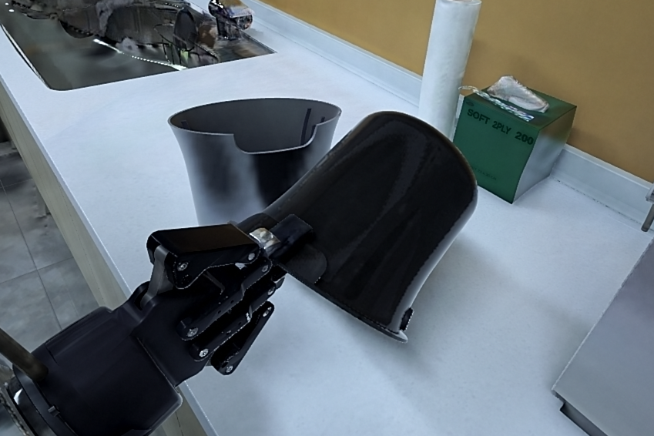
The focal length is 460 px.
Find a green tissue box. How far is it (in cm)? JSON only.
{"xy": [502, 158], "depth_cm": 61.7}
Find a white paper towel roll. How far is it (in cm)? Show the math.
Pixel: (437, 103)
Edges: (425, 60), (465, 69)
Size in pixels = sqrt((465 - 425)^2 + (69 - 60)^2) = 41 px
Real size ≈ 6.1 cm
Depth = focal length * real size / size in pixels = 460 * 6.1 / 41 = 68.4 cm
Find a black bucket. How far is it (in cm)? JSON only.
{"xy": [403, 192], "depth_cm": 33.4}
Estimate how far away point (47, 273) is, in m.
1.600
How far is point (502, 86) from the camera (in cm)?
61.9
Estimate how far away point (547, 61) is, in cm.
67.3
